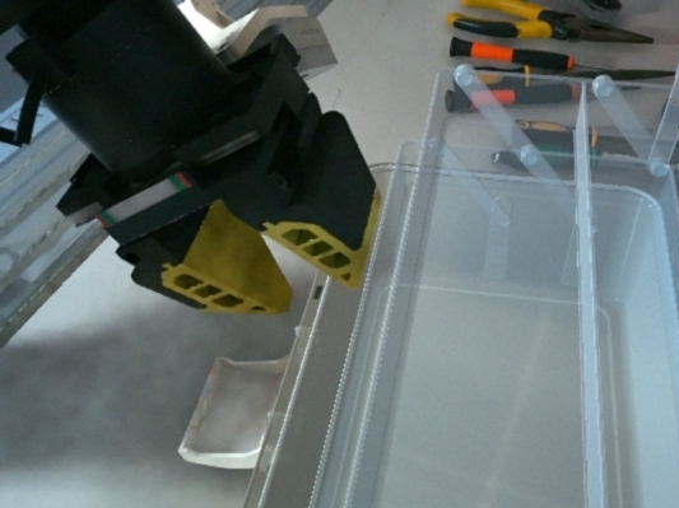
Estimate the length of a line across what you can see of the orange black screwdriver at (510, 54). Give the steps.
Real span ≈ 13.2 cm
Edges: (449, 46), (621, 69)
Apparent span = √((621 - 449)² + (69 - 46)²) = 174 px
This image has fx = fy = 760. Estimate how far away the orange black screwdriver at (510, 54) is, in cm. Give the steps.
Distance from the camera = focal length · real span / apparent span = 760 · 13.2 / 174 = 57.7 cm
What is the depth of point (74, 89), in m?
0.245
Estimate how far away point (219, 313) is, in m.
0.407
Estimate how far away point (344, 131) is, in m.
0.303
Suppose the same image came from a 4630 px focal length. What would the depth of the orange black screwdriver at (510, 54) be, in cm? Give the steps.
Distance from the camera = focal length · real span / apparent span = 4630 · 13.2 / 174 = 351.2 cm
